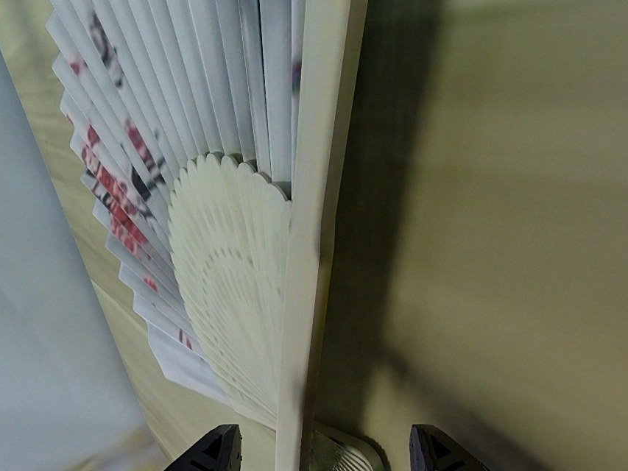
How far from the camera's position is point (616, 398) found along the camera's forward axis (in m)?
0.081

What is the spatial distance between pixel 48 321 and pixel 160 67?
0.353 metres

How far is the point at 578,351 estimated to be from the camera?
3.27 inches

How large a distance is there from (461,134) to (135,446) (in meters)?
0.479

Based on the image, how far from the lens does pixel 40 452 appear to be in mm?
451

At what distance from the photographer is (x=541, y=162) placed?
0.250 feet

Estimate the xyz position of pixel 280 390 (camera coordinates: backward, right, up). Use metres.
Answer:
(-0.126, -0.007, -0.033)

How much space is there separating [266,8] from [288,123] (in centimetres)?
1.9

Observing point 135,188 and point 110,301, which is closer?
point 135,188

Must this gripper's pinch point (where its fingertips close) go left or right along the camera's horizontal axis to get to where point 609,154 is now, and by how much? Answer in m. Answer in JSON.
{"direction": "right", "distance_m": 0.032}

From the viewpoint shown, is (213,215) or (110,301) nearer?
(213,215)

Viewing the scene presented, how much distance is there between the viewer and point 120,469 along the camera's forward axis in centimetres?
47.0

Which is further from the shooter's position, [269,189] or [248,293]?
[248,293]

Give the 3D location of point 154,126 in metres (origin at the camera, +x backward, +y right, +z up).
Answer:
(-0.166, -0.045, 0.031)

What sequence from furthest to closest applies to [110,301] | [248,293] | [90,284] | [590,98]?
1. [90,284]
2. [110,301]
3. [248,293]
4. [590,98]

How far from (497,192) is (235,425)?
6.3cm

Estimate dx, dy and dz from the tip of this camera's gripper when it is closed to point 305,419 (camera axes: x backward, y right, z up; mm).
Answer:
(-9, -4, -1)

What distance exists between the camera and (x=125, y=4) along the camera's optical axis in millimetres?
154

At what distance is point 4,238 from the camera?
16.46 inches

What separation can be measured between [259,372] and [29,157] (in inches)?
12.90

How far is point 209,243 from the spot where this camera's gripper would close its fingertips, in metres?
0.063

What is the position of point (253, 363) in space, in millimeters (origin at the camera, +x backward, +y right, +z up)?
(-167, -17, -36)

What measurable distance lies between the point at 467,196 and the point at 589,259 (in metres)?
0.020

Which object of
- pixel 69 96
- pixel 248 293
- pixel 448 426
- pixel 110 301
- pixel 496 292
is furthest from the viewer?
pixel 110 301

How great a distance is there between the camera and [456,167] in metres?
0.089

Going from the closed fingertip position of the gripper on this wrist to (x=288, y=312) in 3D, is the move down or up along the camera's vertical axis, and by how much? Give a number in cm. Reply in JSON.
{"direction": "up", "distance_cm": 2.3}

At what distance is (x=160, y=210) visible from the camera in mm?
198
